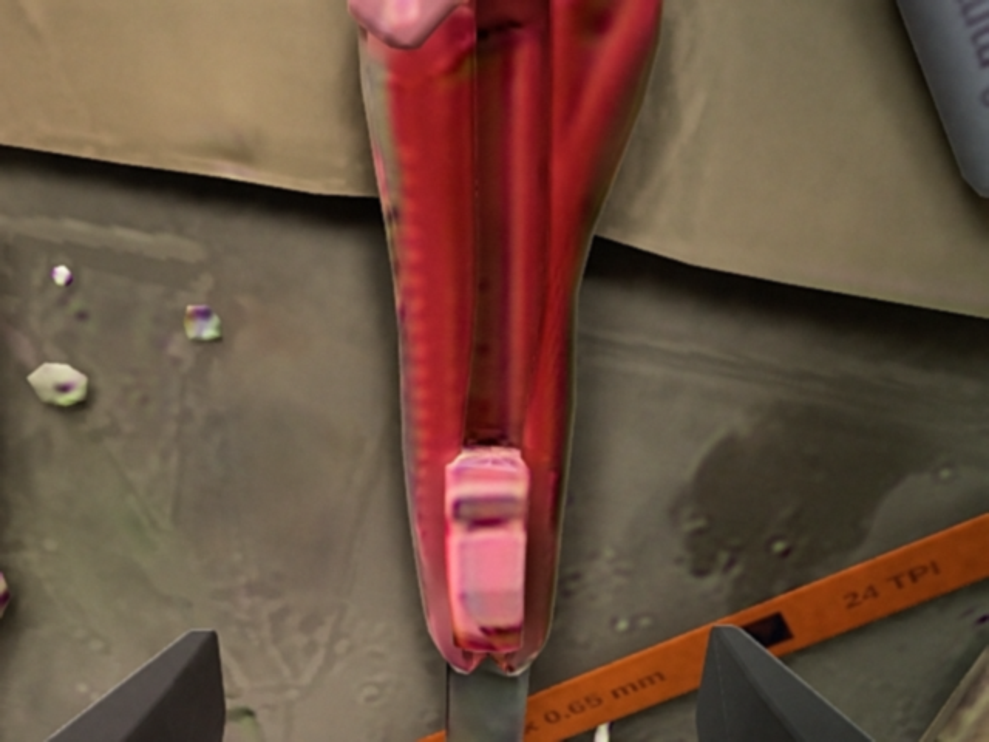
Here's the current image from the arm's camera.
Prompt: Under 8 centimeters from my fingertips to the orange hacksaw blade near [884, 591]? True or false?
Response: false

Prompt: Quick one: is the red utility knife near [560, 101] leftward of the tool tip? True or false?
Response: false

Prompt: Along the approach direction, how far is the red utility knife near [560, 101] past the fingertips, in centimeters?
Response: Approx. 5.6 centimeters.

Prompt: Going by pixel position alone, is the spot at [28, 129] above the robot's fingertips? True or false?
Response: True.

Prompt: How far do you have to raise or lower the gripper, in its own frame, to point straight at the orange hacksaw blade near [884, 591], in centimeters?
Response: You'd move 4.7 centimeters down.

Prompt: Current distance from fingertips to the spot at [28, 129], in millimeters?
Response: Around 110 millimeters, I'd say.

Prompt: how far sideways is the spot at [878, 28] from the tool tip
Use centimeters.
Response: Close to 6.1 centimeters to the right.

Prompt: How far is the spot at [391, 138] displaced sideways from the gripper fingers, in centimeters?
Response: My estimate is 1.1 centimeters to the left.

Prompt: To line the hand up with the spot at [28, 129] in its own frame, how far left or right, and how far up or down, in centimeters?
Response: You'd move 7.0 centimeters to the left and 4.6 centimeters up.

